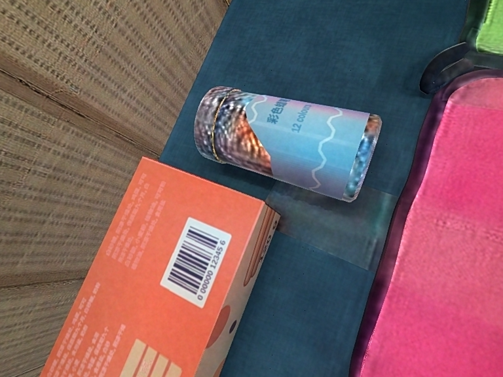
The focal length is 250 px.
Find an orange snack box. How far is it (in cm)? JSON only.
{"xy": [174, 288], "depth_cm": 14.0}
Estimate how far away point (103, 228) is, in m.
0.862
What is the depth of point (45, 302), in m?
0.814
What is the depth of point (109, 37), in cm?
57.3
